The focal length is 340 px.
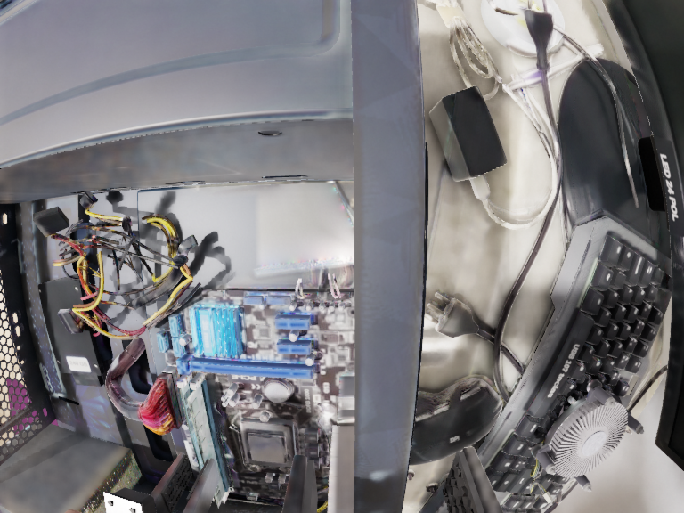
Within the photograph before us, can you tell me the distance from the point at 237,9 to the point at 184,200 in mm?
197

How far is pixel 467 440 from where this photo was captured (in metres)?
0.258

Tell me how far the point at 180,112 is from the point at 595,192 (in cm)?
33.6

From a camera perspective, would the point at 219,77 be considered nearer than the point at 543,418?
Yes

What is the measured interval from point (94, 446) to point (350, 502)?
0.305 m

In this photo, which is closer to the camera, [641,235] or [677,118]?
[677,118]

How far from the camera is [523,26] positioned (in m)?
0.216

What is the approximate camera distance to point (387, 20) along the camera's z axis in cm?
7.0

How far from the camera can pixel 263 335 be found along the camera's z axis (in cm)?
25.2

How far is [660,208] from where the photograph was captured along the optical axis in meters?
0.240

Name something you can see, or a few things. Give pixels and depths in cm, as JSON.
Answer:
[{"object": "white coiled cable", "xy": [452, 10], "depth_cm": 22.0}, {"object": "power cord", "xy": [461, 320], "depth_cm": 26.4}, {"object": "charger block", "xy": [474, 156], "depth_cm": 22.1}]

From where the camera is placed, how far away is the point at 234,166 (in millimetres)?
157

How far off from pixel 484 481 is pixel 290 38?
0.446 ft

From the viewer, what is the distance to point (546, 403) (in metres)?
0.257

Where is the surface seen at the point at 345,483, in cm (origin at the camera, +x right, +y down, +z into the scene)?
(0.2, 13.5, 17.1)

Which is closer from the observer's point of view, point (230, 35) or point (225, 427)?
point (230, 35)

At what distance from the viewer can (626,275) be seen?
9.46 inches

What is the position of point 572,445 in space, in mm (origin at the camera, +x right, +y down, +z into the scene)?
(203, 167, 218)
